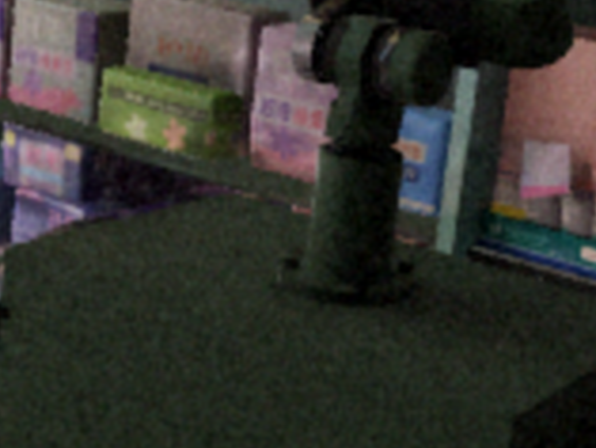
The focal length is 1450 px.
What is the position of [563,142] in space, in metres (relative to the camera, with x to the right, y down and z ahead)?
(0.239, -0.073, 1.301)

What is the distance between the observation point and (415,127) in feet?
4.731

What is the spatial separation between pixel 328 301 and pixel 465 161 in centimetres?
61.6

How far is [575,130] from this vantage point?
1293 millimetres

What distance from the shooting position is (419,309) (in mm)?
724

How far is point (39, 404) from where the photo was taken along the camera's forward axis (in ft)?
2.537

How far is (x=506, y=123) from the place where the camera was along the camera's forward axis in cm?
132.9

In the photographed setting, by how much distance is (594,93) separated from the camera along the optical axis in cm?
127.6

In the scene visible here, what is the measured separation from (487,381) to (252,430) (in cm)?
11.7

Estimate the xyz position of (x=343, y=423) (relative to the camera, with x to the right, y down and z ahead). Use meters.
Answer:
(0.021, 0.088, 0.657)

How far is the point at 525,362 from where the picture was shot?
26.16 inches

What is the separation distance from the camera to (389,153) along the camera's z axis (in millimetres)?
730

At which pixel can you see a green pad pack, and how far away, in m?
(161, 108), 1.610 m
